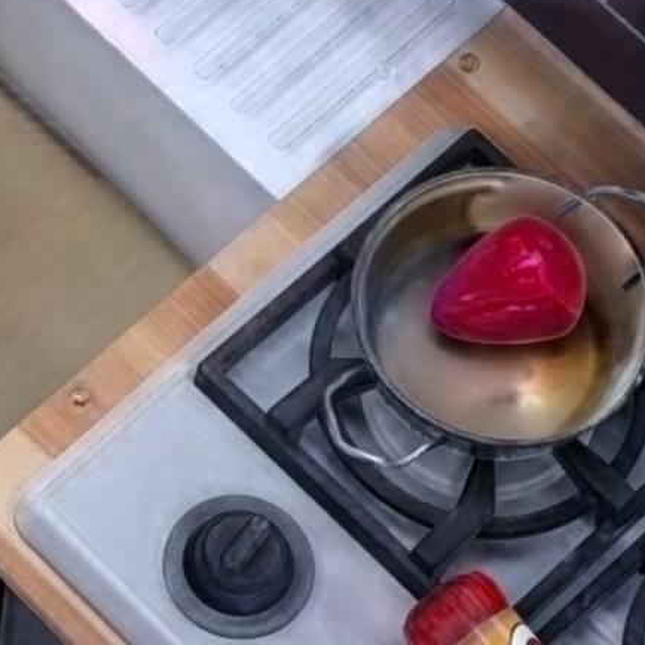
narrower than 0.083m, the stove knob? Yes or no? yes
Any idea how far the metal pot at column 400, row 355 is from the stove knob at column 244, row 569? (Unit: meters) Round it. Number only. 0.1
